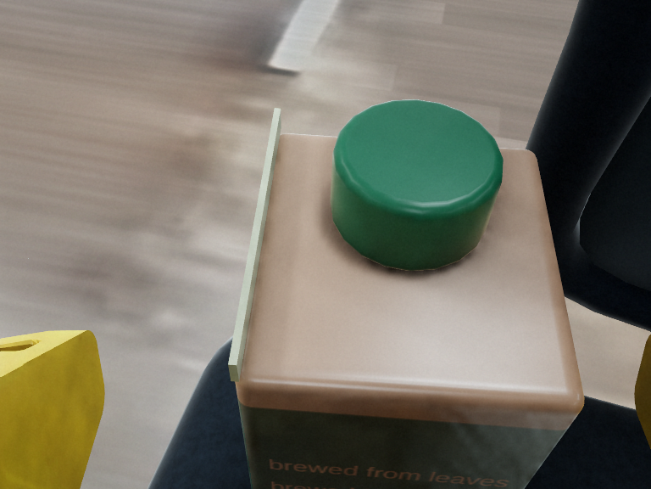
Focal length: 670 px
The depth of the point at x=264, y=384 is 8.1 centimeters.
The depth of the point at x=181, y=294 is 79.9 centimeters.
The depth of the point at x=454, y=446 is 9.1 centimeters.
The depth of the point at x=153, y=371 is 73.2 centimeters.
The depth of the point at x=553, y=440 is 8.7 centimeters.
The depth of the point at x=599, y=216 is 26.5 centimeters.
